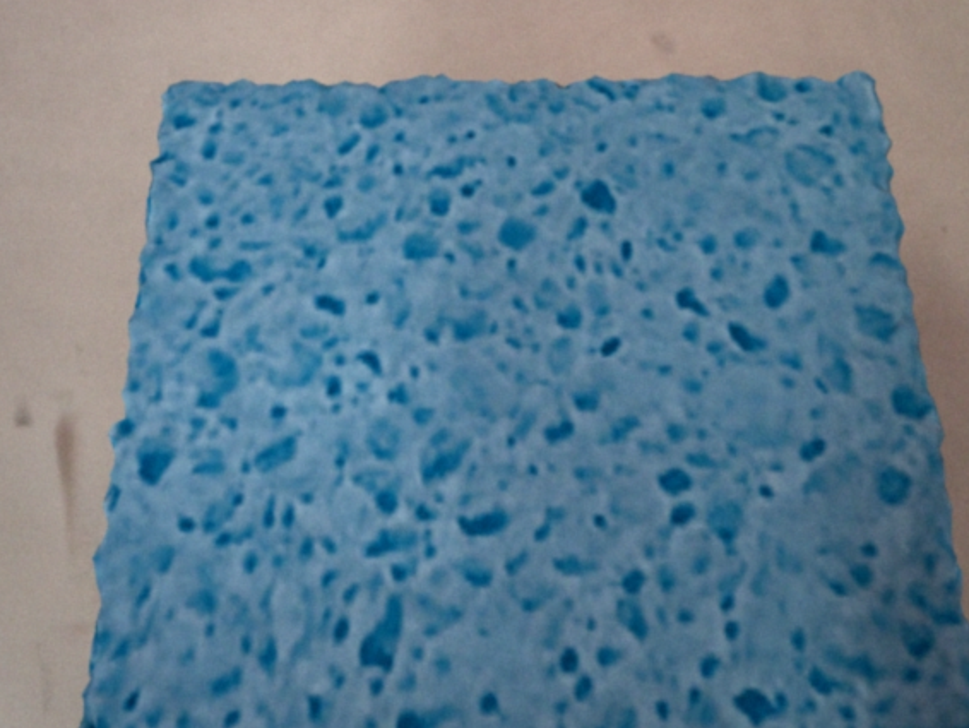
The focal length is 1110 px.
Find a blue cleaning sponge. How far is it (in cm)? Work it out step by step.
Location: (552, 579)
Edges: (114, 459), (942, 459)
Apparent span = 942 − 114 = 828 px
True span ≈ 7.3 cm
Distance from the camera = focal length × true span / apparent span = 1110 × 7.3 / 828 = 9.8 cm
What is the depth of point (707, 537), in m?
0.095
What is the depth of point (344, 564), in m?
0.095
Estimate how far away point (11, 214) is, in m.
0.195
